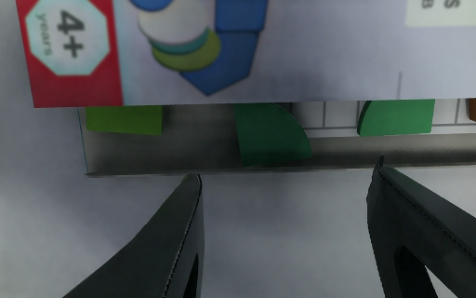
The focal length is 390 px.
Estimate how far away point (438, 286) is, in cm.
16.6
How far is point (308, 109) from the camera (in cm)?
13.5
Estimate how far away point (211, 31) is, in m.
0.102
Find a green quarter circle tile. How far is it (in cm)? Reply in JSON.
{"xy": [256, 122], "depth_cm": 13.2}
